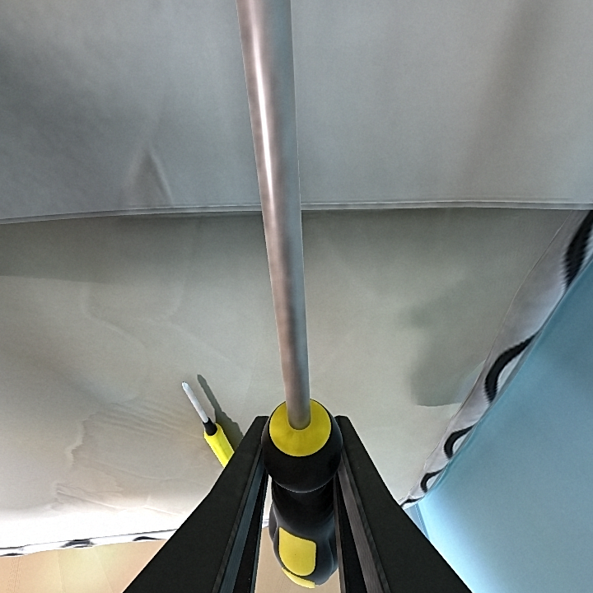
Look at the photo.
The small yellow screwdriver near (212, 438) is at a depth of 8.6 inches.
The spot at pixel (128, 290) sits 5.9 inches from the camera.
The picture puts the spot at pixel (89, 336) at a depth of 6.7 inches.
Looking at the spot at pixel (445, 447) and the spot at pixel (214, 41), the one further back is the spot at pixel (445, 447).
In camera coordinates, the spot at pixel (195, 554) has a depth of 1.8 inches.
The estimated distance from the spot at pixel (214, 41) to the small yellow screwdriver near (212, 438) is 9.6 inches.
